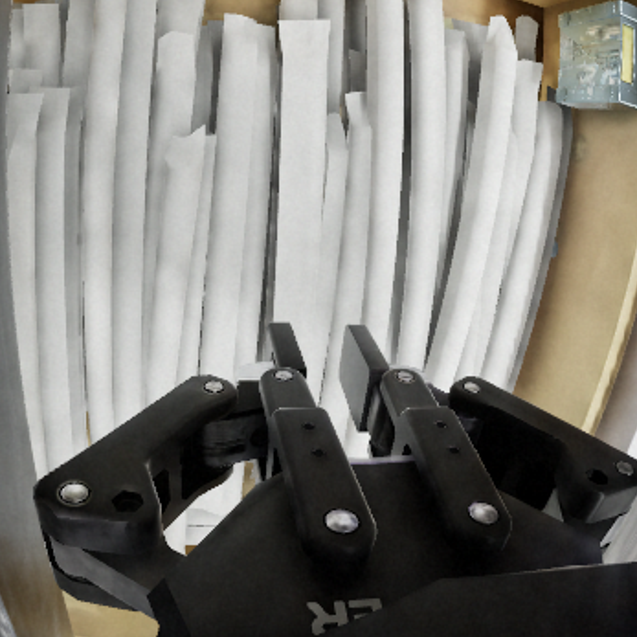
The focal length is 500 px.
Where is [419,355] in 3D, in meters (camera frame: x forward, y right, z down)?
(0.221, 0.045, 0.016)

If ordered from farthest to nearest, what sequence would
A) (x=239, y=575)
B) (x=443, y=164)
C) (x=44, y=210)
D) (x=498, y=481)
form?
1. (x=443, y=164)
2. (x=44, y=210)
3. (x=498, y=481)
4. (x=239, y=575)

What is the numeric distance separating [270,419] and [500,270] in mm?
151

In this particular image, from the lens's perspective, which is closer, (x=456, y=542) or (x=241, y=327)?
(x=456, y=542)

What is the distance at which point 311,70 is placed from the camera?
0.549 ft

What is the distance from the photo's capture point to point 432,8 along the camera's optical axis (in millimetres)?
166

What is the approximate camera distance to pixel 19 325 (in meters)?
0.159

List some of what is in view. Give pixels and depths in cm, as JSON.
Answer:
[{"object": "wrapped straw", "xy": [303, 116], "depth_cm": 17.3}]

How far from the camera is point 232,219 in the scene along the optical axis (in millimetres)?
193

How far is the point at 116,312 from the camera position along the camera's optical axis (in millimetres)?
187

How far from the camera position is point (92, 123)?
147mm

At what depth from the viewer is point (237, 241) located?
0.646 ft

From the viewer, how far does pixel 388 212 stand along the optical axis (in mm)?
186

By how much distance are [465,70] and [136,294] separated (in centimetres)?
16.4

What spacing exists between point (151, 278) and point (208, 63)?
9.2 centimetres

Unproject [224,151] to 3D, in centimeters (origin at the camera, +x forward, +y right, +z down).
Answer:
(18.3, -3.5, -6.4)

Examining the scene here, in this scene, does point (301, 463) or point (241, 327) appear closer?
point (301, 463)

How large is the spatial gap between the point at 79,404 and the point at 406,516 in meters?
0.165
